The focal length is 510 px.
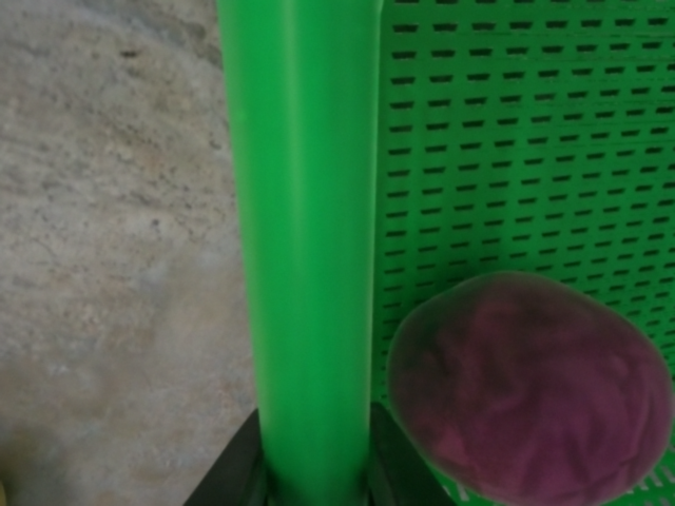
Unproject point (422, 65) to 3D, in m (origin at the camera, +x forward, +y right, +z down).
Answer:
(0.144, 0.024, -0.053)

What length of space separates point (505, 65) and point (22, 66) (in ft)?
0.436

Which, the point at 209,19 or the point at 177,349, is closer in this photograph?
the point at 209,19

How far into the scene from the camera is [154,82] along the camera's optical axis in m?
0.139

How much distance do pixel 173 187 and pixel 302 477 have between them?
10.8 cm

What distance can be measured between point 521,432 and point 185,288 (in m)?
0.110

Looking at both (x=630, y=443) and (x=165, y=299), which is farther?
(x=165, y=299)

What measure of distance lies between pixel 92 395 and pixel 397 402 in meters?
0.107

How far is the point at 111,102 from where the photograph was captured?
0.455 ft

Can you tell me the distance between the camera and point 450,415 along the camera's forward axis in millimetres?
130

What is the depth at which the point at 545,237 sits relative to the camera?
182mm

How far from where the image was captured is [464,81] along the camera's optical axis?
0.490 ft

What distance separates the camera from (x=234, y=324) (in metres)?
0.177

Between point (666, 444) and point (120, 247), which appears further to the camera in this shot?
point (120, 247)

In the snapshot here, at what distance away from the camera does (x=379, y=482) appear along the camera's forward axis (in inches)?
2.77

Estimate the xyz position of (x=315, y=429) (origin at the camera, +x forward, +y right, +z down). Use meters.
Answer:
(0.062, -0.003, 0.022)

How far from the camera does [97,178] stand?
0.146m
